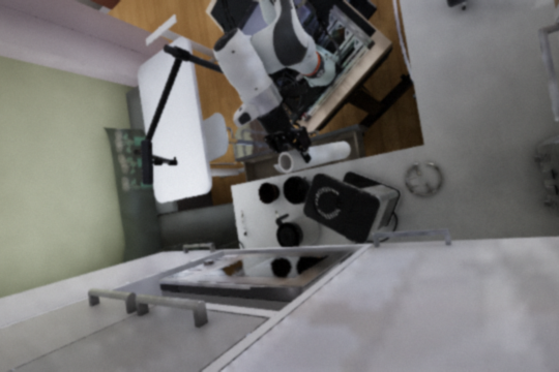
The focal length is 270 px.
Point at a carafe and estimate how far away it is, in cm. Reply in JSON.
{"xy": [306, 227], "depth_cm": 130.4}
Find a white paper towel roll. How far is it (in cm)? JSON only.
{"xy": [326, 154], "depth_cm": 81.9}
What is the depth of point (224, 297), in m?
0.622
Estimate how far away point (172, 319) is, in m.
0.435
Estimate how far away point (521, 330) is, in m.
0.266
